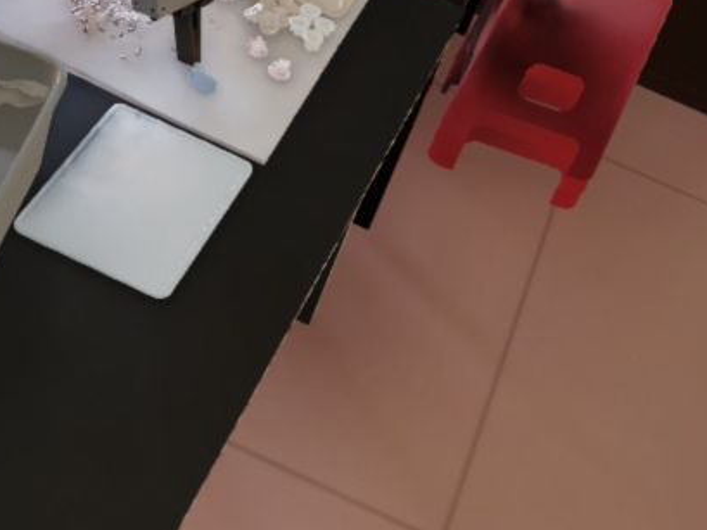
From where this photo was taken, how far away is the surface at (279, 87)? Reply in plain English.
Answer:
The camera is 5.2 feet from the surface at (279, 87).
does the camera sit more than 7 feet from the white tray at (158, 175)
(Y/N)
Answer:
N.
Checking: how far is the surface at (184, 40) from my camera right now? Reply in plain English.
Answer:
5.0 feet, roughly.
Estimate the distance that separates the white tray at (158, 175) and the surface at (151, 285). Reply in plain English.
Answer:
Roughly 0.6 feet.
how far away is the surface at (215, 28) from the camera in this shot
Reply in plain English.
Answer:
The depth is 5.3 feet.
Checking: how far is the surface at (156, 145) from the surface at (279, 87)? Reply in plain English.
Answer:
Estimated: 0.7 feet.
Distance from camera to the surface at (265, 151): does it exceed 8 feet? (Y/N)
Answer:
N.
